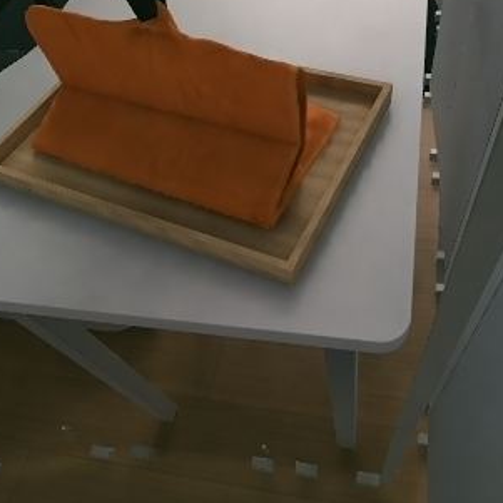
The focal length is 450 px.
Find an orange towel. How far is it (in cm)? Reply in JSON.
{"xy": [189, 149], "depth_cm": 47.8}
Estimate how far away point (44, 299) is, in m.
0.451
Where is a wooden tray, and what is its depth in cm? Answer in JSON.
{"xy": [19, 132], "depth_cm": 55.6}
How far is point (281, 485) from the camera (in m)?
1.046
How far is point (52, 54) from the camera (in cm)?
51.3
